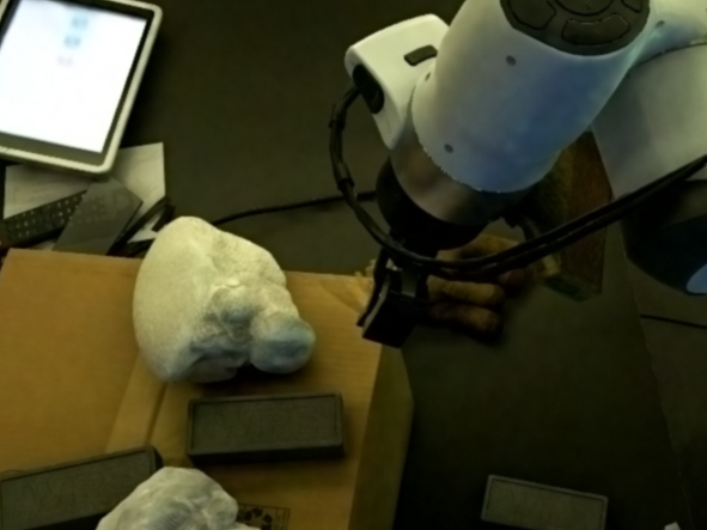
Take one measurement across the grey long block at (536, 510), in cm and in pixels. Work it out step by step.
Actual size: about 12.5 cm
Edge pixels: (483, 500), (605, 524)
Apparent size = sqrt((605 - 483)^2 + (524 - 500)^2) = 124 px
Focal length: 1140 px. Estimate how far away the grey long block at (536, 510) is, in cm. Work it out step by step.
Distance = focal length * actual size / apparent size = 1140 * 12.5 / 124 = 114.9 cm
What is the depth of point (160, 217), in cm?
138.0
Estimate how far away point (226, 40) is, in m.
1.538
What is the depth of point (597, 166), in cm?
71.5
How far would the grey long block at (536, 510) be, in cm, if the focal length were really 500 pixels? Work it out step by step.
Distance = focal length * actual size / apparent size = 500 * 12.5 / 124 = 50.4 cm
